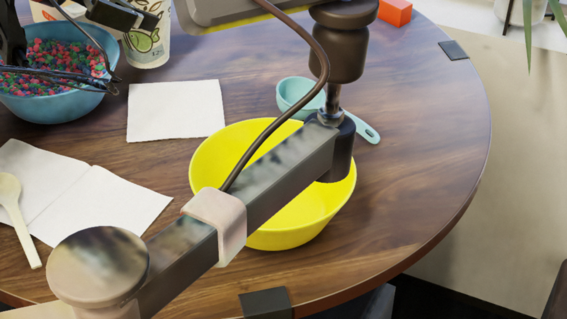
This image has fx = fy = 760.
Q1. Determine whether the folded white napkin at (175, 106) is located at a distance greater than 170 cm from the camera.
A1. Nope.

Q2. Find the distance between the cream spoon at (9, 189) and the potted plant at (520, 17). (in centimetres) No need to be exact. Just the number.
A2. 103

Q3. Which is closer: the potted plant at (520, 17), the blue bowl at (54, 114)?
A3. blue bowl

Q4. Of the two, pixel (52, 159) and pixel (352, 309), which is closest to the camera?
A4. pixel (52, 159)

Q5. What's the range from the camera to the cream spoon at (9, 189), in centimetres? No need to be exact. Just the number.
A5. 86

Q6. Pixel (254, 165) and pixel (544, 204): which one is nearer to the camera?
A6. pixel (254, 165)

